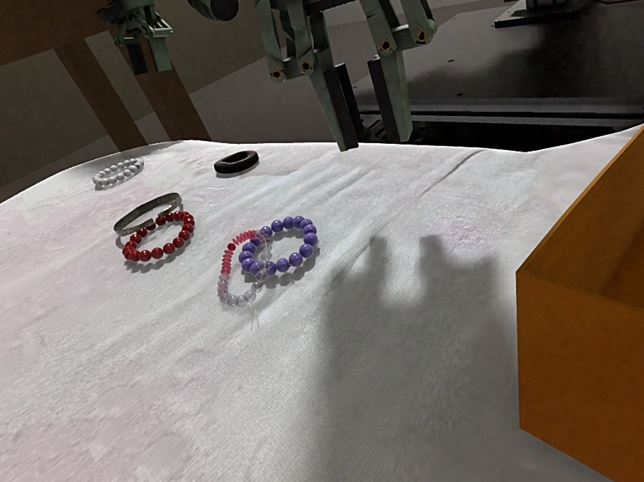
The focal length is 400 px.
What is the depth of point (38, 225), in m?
0.467
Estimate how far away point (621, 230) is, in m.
0.184
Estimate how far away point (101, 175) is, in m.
0.542
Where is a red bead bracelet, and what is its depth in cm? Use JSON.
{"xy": [187, 218], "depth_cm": 34.6}
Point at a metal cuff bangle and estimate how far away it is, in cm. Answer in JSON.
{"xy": [165, 199], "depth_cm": 40.3}
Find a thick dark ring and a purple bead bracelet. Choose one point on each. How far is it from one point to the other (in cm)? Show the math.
Thick dark ring: pixel (231, 167), depth ≈ 42.1 cm
Purple bead bracelet: pixel (284, 263), depth ≈ 25.9 cm
Difference in the image plane ≈ 10.8 cm
Depth difference = 42.1 − 25.9 = 16.2 cm
Distance = √(difference in the image plane² + depth difference²) = √(10.8² + 16.2²) = 19.5 cm
